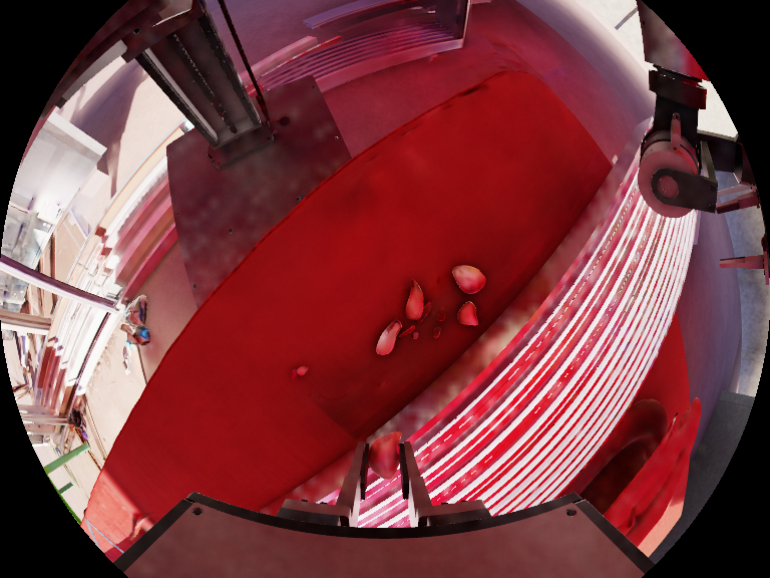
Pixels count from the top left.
Q1. How far ahead along the tool axis is the striped slab at pixel (503, 434) from the TCP (cm)? Roughly is fine. Number only.
A1. 5

Q2. In the photo, does the striped slab at pixel (503, 434) appear to the left of the hand? Yes or no?
A2. No

